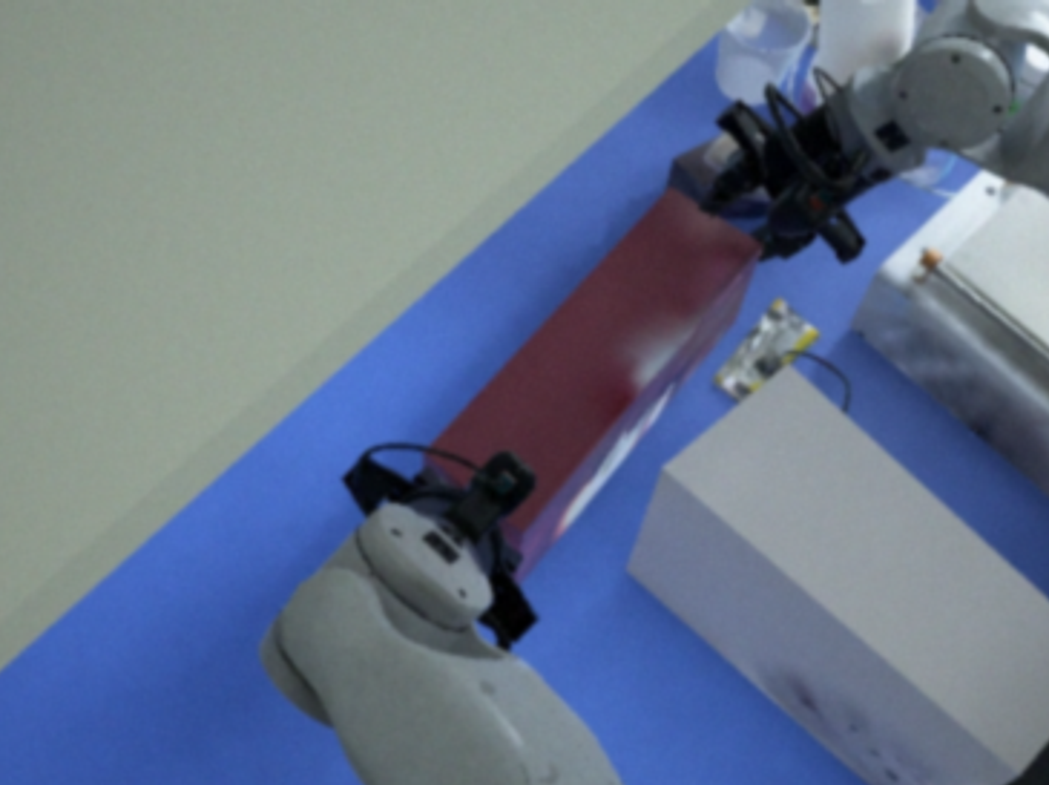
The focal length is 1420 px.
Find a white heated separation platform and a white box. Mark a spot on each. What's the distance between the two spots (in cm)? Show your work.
White heated separation platform: at (1001, 320), depth ≈ 111.0 cm
White box: at (814, 553), depth ≈ 91.3 cm
Difference across the image ≈ 23.0 cm
Depth difference = 111.0 - 91.3 = 19.7 cm
Total distance = sqrt(difference across the image^2 + depth difference^2) = sqrt(23.0^2 + 19.7^2) = 30.3 cm
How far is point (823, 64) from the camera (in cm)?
110.2
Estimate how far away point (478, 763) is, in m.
0.633
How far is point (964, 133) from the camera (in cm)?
93.2
